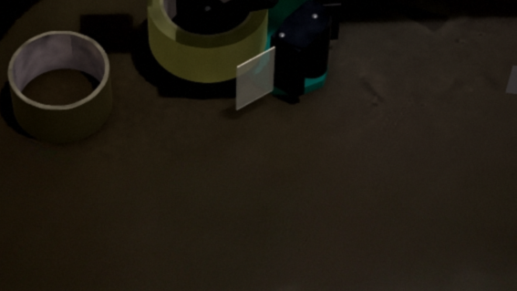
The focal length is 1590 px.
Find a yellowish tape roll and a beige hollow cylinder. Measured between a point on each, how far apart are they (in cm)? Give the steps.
Yellowish tape roll: pixel (198, 61), depth ~ 131.4 cm
Beige hollow cylinder: pixel (79, 127), depth ~ 131.5 cm
Difference in the image plane ~ 11.2 cm
Depth difference = 131.5 - 131.4 = 0.1 cm
Total distance = sqrt(difference in the image plane**2 + depth difference**2) = sqrt(11.2**2 + 0.1**2) = 11.2 cm
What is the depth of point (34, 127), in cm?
131.8
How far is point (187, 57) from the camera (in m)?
1.313
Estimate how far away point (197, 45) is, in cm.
130.0
